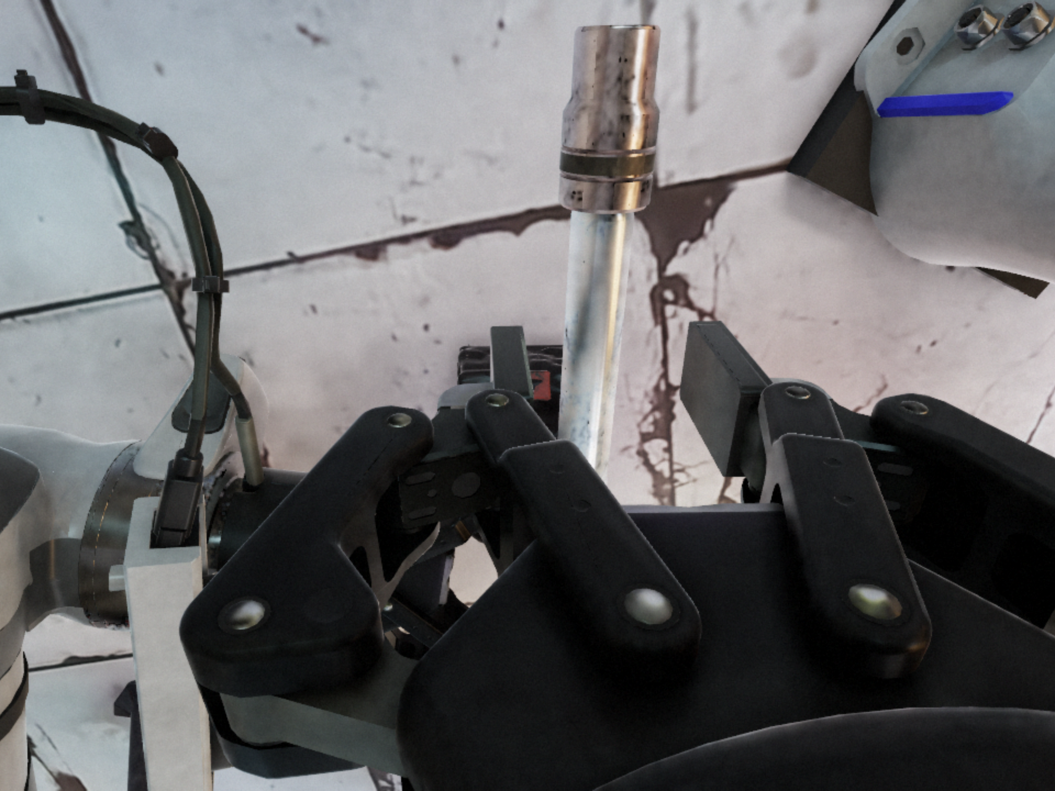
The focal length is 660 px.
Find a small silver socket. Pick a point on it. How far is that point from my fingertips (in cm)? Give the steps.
Where the fingertips would meet: pixel (601, 355), depth ≈ 17.3 cm
Small silver socket: pixel (622, 81), depth ≈ 14.0 cm
Forward = object depth − fingertip depth = 14.0 − 17.3 = -3.3 cm
Right of the fingertips ≈ -0.2 cm
Down from the fingertips ≈ -5.6 cm
Straight-line distance = √(forward² + right² + down²) = √((-3.3)² + (-0.2)² + (-5.6)²) = 6.5 cm
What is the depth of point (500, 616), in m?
0.083
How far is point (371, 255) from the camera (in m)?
0.403
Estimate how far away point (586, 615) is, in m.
0.078
